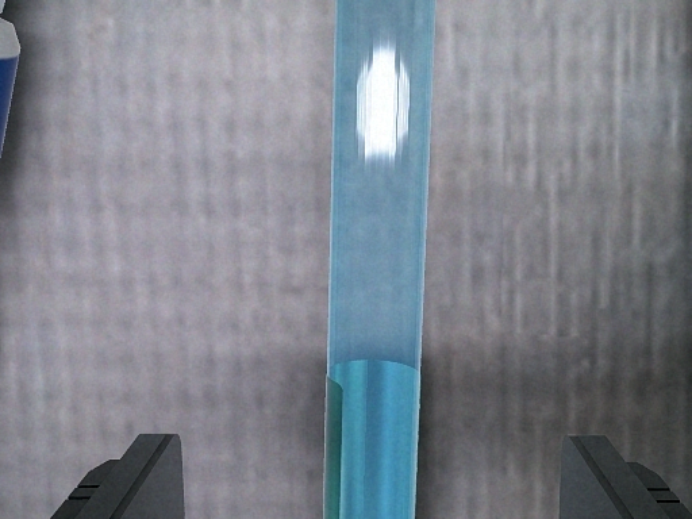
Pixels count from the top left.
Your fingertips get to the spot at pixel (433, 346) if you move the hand 1.8 centimetres to the right, 0.3 centimetres up and 8.2 centimetres forward.
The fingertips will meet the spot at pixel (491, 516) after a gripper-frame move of 3.7 centimetres to the right, 5.0 centimetres down and 8.0 centimetres forward.
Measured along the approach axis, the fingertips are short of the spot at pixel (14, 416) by 8.1 centimetres.
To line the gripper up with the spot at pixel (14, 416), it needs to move 10.7 centimetres to the left.
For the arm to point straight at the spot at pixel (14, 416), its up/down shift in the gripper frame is 2.0 centimetres down.
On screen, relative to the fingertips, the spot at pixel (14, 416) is higher.
